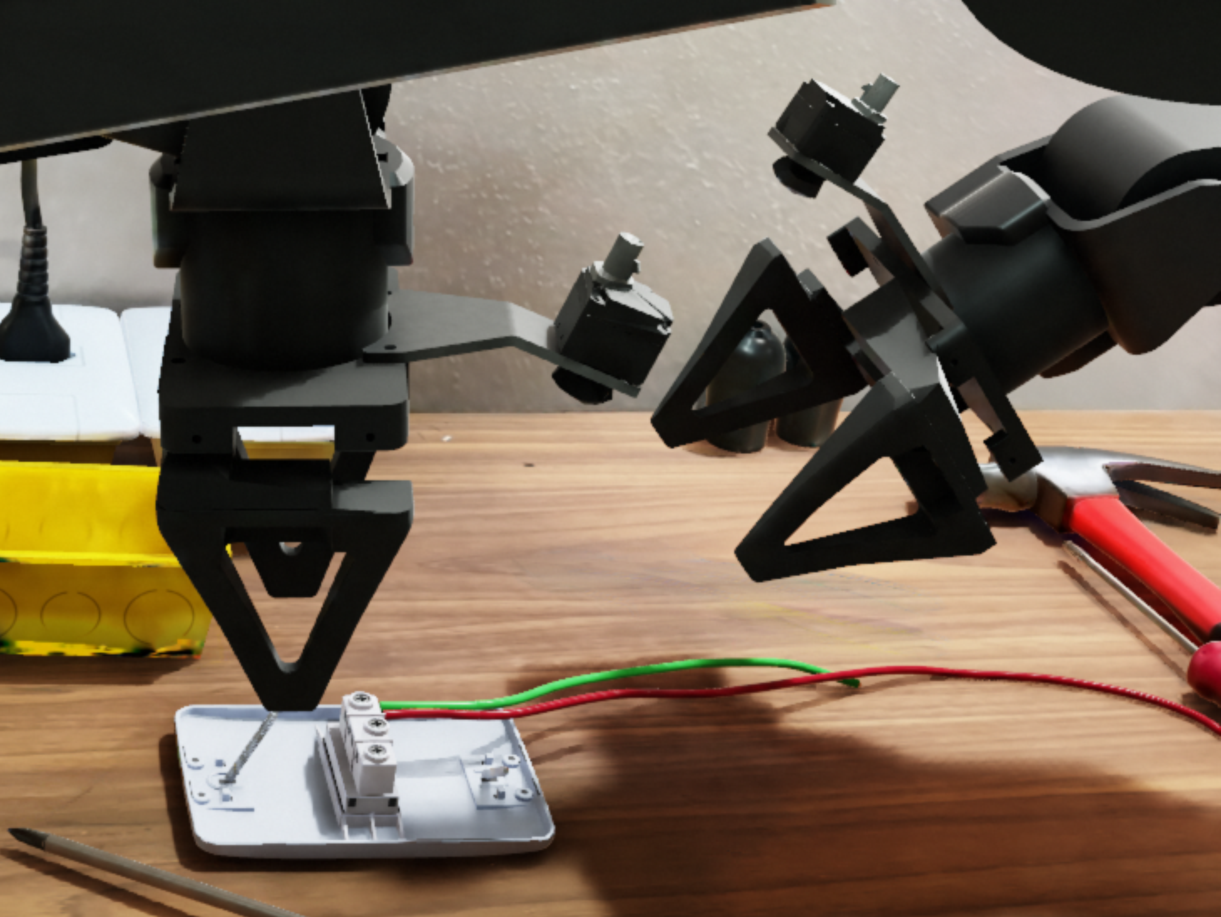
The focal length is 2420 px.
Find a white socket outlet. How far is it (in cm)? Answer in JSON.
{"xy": [424, 778], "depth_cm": 83.5}
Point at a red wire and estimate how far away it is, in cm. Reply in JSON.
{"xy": [410, 715], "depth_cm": 83.0}
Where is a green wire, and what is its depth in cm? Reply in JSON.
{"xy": [638, 671], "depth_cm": 88.8}
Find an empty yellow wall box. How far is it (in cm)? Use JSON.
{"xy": [92, 556], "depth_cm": 86.0}
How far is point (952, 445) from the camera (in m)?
0.77
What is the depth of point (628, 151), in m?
1.07
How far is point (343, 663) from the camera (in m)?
0.90
